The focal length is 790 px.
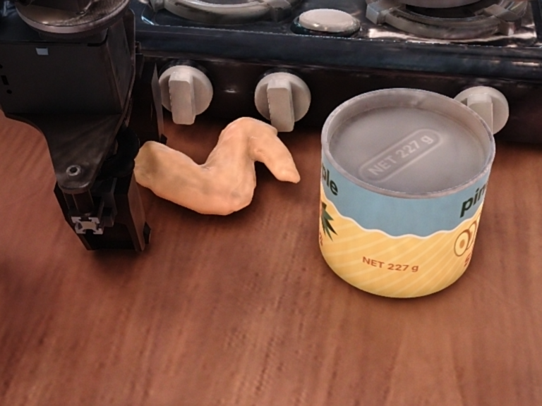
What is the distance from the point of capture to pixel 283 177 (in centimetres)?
35.0

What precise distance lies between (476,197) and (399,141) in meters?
0.039

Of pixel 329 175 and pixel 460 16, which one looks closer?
pixel 329 175

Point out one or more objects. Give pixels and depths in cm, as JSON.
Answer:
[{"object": "chicken wing", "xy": [159, 168], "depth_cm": 34.5}]

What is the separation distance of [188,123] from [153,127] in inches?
1.30

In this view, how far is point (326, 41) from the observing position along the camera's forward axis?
0.371 meters

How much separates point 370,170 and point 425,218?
2.9cm

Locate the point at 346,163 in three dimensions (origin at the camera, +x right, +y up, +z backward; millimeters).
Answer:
(29, 15, -301)

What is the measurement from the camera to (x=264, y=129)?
366 millimetres

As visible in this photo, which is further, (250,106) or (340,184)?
(250,106)

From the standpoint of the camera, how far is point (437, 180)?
0.293m

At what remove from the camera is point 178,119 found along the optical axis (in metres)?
0.383

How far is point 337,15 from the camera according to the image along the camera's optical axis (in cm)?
38.2

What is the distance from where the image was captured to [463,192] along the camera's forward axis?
0.924 ft

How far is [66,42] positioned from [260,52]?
123 millimetres

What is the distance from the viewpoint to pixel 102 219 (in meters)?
0.296

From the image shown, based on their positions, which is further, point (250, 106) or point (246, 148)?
point (250, 106)

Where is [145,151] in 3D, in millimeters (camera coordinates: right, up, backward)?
(-56, 23, -352)
